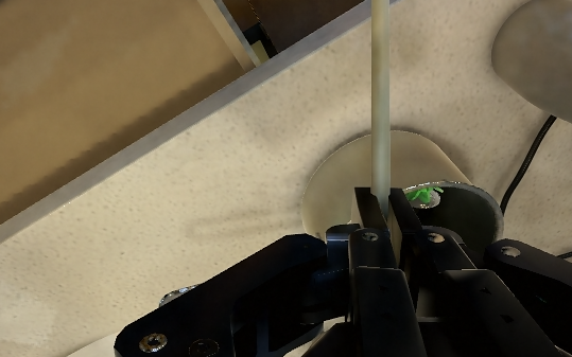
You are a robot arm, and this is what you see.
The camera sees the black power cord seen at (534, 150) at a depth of 458 mm.
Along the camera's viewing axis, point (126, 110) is 544 mm out.
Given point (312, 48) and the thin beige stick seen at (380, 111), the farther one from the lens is point (312, 48).
